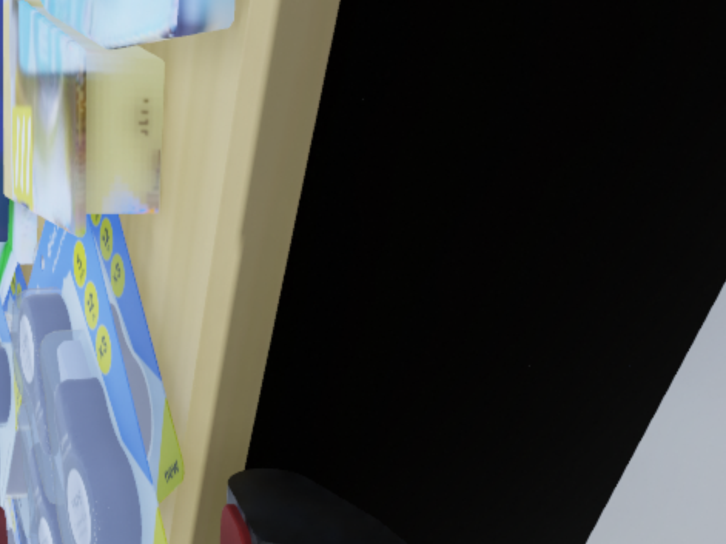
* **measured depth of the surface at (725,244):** 345 millimeters
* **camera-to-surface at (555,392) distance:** 328 millimeters
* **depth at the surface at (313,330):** 242 millimeters
